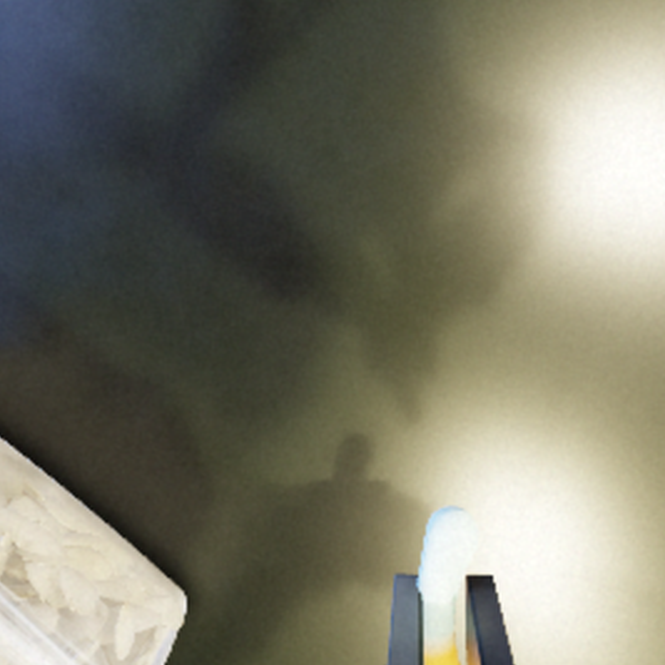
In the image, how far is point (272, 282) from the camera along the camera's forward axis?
200 mm

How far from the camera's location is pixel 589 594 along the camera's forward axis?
20.3 centimetres

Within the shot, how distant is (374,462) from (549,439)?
6.5cm

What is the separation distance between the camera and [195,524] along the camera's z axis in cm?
22.7

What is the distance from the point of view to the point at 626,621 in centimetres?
20.2

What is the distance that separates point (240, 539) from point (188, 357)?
0.071 meters

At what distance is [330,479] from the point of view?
0.698 feet

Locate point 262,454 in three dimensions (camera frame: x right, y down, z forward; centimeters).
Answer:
(-2.0, 4.0, 21.6)

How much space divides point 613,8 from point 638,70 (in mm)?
24

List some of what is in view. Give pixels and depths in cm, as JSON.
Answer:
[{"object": "clear plastic container", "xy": [78, 569], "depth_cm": 20.6}, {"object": "gummy worm", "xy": [459, 526], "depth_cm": 12.5}]

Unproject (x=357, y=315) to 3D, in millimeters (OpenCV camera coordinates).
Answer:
(14, -10, 196)

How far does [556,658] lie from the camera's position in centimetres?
21.1

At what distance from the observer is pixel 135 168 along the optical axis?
0.201m

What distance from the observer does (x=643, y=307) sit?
0.174 m

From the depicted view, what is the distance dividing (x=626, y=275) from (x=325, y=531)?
0.147 metres
